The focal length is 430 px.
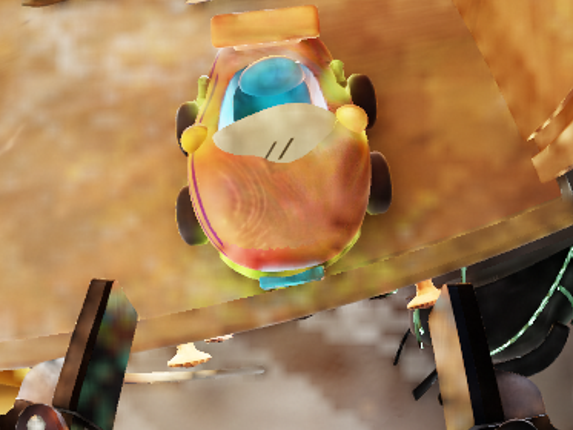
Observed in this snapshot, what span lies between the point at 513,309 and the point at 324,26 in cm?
47.7

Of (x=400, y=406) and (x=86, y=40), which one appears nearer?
(x=86, y=40)

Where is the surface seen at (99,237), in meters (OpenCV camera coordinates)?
(-0.099, 0.014, 0.211)

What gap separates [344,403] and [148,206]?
30.95 inches

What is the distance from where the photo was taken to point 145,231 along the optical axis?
0.690 feet

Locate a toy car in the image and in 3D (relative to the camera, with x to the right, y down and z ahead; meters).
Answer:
(280,221), at (-0.002, 0.002, 0.148)

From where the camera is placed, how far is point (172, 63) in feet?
0.762

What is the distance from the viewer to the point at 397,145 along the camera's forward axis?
0.700 feet

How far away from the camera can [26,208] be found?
0.711 ft

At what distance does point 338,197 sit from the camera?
0.150 meters

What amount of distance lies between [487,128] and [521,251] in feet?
2.723

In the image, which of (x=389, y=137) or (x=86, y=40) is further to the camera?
(x=86, y=40)

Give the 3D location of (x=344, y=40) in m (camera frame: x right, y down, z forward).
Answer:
(0.034, -0.101, 0.230)

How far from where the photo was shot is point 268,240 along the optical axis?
0.151m

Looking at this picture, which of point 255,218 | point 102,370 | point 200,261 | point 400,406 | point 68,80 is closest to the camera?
point 102,370

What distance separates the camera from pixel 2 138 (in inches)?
8.99

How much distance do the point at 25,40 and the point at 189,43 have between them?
0.132 metres

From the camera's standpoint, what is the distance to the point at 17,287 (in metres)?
0.206
